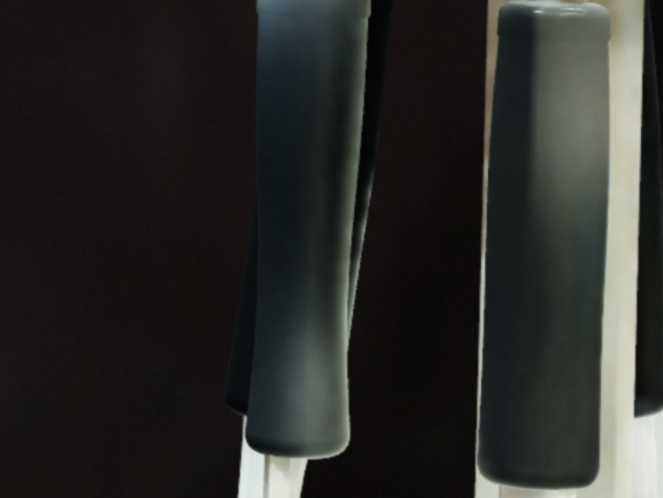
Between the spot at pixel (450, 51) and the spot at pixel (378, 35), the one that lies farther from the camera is the spot at pixel (450, 51).
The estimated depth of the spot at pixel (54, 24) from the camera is 108 centimetres.
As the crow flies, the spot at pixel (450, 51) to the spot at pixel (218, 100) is 6 centimetres.
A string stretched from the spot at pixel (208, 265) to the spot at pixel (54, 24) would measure 6 centimetres.
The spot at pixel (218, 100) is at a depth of 111 centimetres.
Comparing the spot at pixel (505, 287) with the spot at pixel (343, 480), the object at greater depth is the spot at pixel (343, 480).
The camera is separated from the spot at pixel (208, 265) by 111 centimetres.
